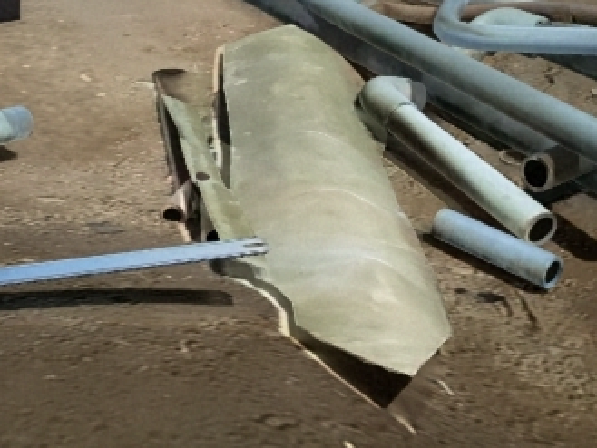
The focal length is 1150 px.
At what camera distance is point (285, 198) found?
2.748 feet

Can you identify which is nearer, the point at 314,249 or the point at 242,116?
the point at 314,249

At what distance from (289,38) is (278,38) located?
0.44 inches

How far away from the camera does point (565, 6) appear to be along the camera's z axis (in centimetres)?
118.6

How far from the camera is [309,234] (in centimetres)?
76.6

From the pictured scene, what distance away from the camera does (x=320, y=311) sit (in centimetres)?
66.0

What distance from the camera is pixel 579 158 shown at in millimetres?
901

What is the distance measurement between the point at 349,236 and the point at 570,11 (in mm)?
524

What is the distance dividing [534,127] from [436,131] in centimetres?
8.4

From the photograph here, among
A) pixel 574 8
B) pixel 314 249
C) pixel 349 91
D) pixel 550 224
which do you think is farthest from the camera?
pixel 574 8

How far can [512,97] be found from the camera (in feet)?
3.032

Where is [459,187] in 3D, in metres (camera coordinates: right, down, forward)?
(0.127, -0.028, 0.921)

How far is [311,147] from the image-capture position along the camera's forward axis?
0.921 meters

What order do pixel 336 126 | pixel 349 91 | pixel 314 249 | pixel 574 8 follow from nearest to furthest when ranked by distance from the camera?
pixel 314 249, pixel 336 126, pixel 349 91, pixel 574 8

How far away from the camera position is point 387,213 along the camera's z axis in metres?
0.844

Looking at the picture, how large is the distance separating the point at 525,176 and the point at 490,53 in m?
0.229

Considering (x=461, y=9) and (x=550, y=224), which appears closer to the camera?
(x=550, y=224)

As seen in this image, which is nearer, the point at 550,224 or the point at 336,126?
the point at 550,224

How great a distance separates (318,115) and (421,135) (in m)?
0.104

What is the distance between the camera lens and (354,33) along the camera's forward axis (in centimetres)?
113.7

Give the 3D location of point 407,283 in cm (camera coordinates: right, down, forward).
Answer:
(6.6, 3.7, 70.8)

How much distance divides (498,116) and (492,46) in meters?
0.063

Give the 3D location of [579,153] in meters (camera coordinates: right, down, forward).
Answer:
(0.206, -0.052, 0.862)
